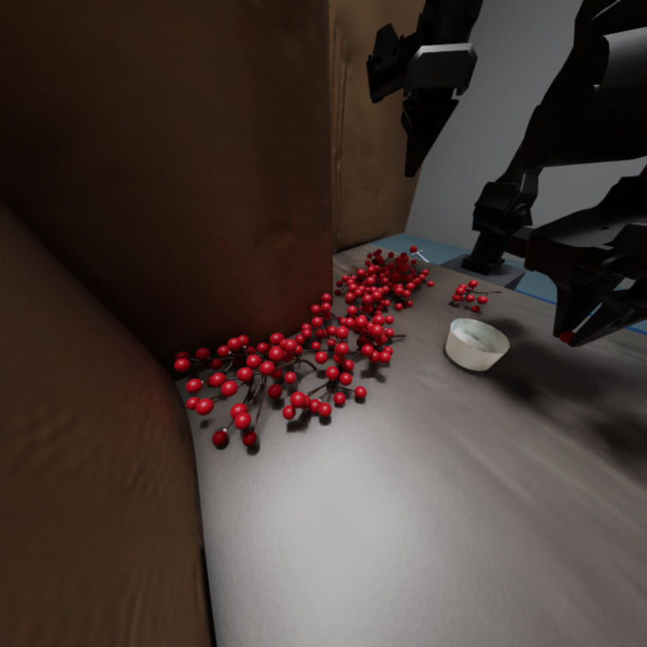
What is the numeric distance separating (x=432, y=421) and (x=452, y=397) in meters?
0.04

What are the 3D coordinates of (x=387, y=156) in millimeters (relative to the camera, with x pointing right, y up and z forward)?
(162, 425, 501)

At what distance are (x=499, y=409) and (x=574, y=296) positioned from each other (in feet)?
0.43

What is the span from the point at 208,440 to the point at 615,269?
1.108 ft

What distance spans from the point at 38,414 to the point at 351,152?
1.909ft

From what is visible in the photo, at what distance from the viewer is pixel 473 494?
154 millimetres

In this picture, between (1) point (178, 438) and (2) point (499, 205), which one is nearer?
(1) point (178, 438)

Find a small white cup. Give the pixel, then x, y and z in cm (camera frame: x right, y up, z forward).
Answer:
(467, 350), at (16.5, -3.0, 22.5)

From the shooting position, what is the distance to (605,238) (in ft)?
0.42

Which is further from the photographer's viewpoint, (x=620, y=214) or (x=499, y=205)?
(x=499, y=205)

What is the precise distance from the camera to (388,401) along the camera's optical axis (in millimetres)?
216

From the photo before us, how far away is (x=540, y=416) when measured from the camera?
198mm

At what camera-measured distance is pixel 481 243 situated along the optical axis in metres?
0.42

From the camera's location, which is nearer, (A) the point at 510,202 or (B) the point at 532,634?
(B) the point at 532,634

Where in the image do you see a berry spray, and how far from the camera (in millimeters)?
(275,393), 198 millimeters

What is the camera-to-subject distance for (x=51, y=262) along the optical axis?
0.444 feet

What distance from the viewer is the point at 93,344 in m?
0.12

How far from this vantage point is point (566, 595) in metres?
0.12

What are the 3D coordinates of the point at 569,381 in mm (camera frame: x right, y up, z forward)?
(283, -66, 227)
